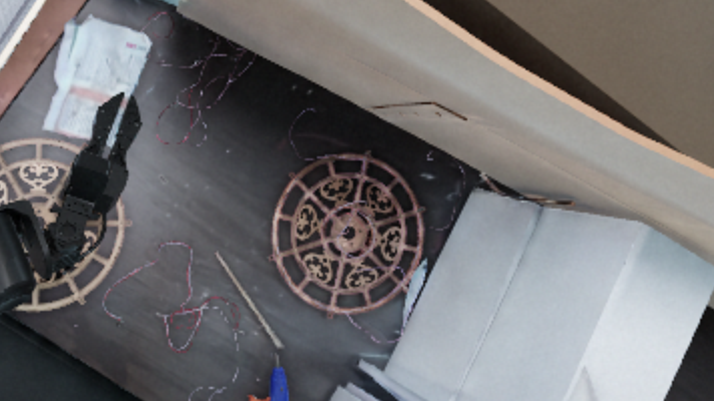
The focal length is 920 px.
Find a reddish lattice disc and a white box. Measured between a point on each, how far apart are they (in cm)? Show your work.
Reddish lattice disc: at (343, 219), depth ≈ 152.8 cm
White box: at (612, 333), depth ≈ 113.8 cm
Gap in the image plane ≈ 31.9 cm
Depth gap = 152.8 - 113.8 = 39.0 cm
Straight-line distance = √(gap in the image plane² + depth gap²) = √(31.9² + 39.0²) = 50.4 cm
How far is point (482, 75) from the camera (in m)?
0.771
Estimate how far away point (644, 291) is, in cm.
115.2
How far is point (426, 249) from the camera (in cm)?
156.6
